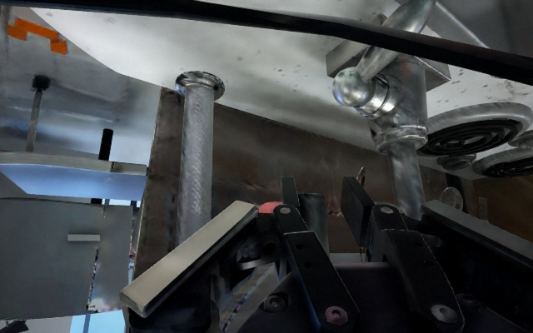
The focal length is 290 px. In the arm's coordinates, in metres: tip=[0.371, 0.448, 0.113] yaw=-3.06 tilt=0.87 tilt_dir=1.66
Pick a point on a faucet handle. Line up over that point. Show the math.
Faucet handle: at (356, 91)
Spot straight below the gripper: (305, 30)
Error right in the image ≈ 0.029 m
Error up in the image ≈ 0.002 m
Image right, in the arm's axes = (cos(yaw), sin(yaw)) = (cos(-3.06), sin(-3.06)) = (-0.997, -0.082)
Image up, in the arm's axes = (-sin(yaw), cos(yaw)) = (0.082, -0.997)
Move = error right · image right + error up · image up = 0.029 · (-0.997, -0.082) + 0.002 · (0.082, -0.997) = (-0.029, -0.004) m
Goal = tip + move = (0.371, 0.448) + (-0.029, -0.004) = (0.342, 0.444) m
Distance to move = √((-0.029)² + (-0.004)²) = 0.029 m
Already lined up (within 0.02 m)? 0.029 ≥ 0.02, so no
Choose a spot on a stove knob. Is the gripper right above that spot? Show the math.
Stove knob: at (450, 165)
Spot straight below the gripper: (305, 30)
Error right in the image ≈ 0.260 m
Error up in the image ≈ -0.273 m
Image right, in the arm's axes = (cos(yaw), sin(yaw)) = (cos(-3.06), sin(-3.06)) = (-0.997, -0.082)
Image up, in the arm's axes = (-sin(yaw), cos(yaw)) = (0.082, -0.997)
Move = error right · image right + error up · image up = 0.260 · (-0.997, -0.082) + (-0.273) · (0.082, -0.997) = (-0.282, 0.251) m
Goal = tip + move = (0.371, 0.448) + (-0.282, 0.251) = (0.089, 0.699) m
Distance to move = √((-0.282)² + 0.251²) = 0.378 m
Lined up (within 0.02 m)? 0.378 ≥ 0.02, so no
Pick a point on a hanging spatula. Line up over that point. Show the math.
Hanging spatula: at (485, 207)
Spot straight below the gripper: (305, 30)
Error right in the image ≈ 0.307 m
Error up in the image ≈ -0.286 m
Image right, in the arm's axes = (cos(yaw), sin(yaw)) = (cos(-3.06), sin(-3.06)) = (-0.997, -0.082)
Image up, in the arm's axes = (-sin(yaw), cos(yaw)) = (0.082, -0.997)
Move = error right · image right + error up · image up = 0.307 · (-0.997, -0.082) + (-0.286) · (0.082, -0.997) = (-0.330, 0.260) m
Goal = tip + move = (0.371, 0.448) + (-0.330, 0.260) = (0.041, 0.708) m
Distance to move = √((-0.330)² + 0.260²) = 0.420 m
Already lined up (within 0.02 m)? 0.420 ≥ 0.02, so no
